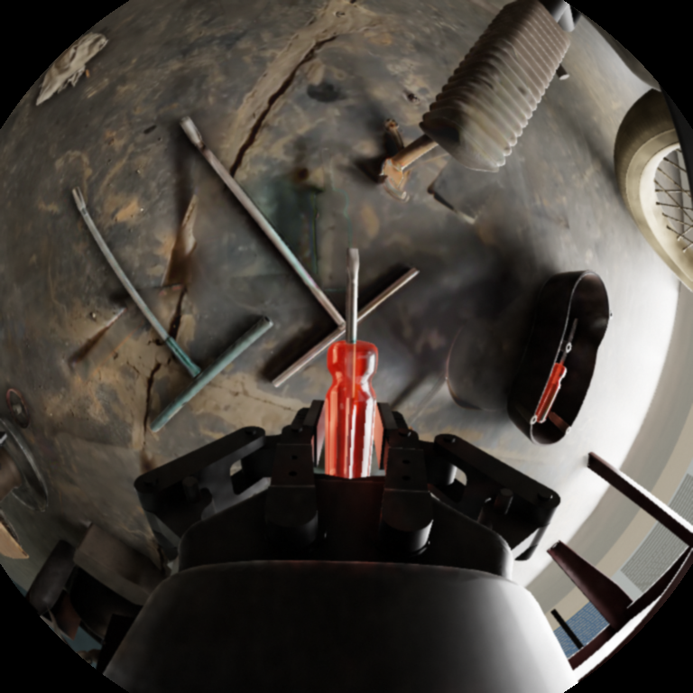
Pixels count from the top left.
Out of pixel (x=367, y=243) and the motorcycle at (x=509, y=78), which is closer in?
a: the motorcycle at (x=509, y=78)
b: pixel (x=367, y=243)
a
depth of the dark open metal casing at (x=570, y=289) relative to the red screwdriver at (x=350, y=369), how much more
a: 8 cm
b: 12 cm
b
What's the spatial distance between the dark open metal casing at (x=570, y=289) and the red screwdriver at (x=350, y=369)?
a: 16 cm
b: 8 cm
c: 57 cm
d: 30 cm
d
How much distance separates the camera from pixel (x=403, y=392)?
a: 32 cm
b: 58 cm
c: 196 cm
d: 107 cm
a
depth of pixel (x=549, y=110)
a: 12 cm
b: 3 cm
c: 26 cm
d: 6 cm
c
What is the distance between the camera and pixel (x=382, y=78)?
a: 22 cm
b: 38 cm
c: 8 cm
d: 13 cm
a
